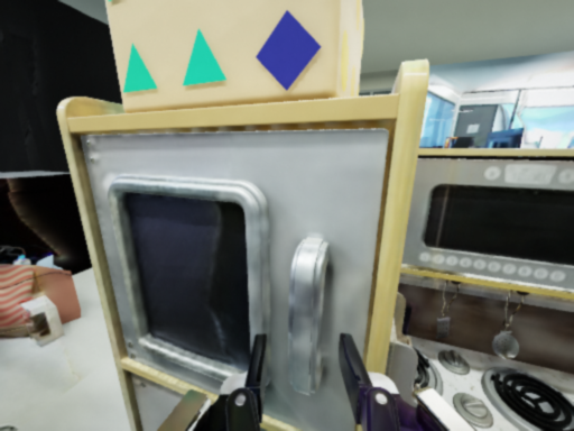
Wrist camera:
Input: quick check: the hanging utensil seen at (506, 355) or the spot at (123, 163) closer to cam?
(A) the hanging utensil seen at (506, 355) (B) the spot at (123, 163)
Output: B
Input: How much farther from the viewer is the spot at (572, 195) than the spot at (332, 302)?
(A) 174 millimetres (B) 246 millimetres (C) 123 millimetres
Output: C
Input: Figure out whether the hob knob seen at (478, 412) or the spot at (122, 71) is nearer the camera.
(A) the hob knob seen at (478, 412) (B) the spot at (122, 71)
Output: B
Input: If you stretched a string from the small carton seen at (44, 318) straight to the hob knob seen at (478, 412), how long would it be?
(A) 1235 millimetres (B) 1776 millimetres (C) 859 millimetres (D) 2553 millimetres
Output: B
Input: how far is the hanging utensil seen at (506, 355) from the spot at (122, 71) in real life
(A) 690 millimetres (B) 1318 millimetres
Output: A
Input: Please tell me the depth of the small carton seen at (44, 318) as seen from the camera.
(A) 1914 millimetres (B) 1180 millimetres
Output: B
